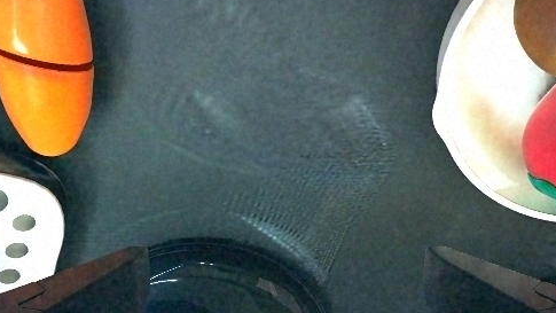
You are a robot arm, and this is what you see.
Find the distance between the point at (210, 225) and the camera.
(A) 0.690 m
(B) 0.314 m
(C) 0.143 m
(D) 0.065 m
B
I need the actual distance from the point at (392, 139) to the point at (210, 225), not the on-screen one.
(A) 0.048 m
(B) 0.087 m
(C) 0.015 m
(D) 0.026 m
B
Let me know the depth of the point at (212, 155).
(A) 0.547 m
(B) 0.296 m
B
